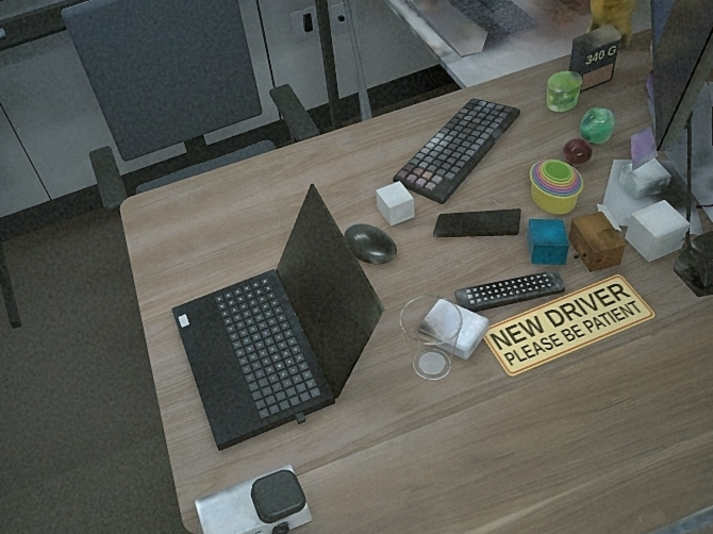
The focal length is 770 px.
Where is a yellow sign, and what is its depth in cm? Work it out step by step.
Position in the image: (513, 336)
Edge pixels: (494, 354), (637, 294)
Apparent size = sqrt((637 - 494)^2 + (354 - 294)^2) = 155 px
Real size ≈ 26.4 cm
Depth = focal length * real size / apparent size = 770 * 26.4 / 155 = 131.1 cm
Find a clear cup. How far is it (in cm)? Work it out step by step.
Position in the image: (431, 326)
Edge pixels: (423, 295), (447, 373)
Apparent size = sqrt((447 - 423)^2 + (373 - 295)^2) = 82 px
Real size ≈ 13.3 cm
Depth = focal length * real size / apparent size = 770 * 13.3 / 82 = 124.9 cm
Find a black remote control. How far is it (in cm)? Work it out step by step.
Position in the image: (512, 291)
Edge pixels: (456, 302), (562, 281)
Apparent size = sqrt((562 - 456)^2 + (302 - 281)^2) = 108 px
Real size ≈ 18.1 cm
Depth = focal length * real size / apparent size = 770 * 18.1 / 108 = 129.0 cm
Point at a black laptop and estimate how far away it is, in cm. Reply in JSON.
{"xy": [262, 359], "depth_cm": 128.5}
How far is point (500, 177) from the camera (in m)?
1.500
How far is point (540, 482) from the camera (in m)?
1.052
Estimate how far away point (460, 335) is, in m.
1.249
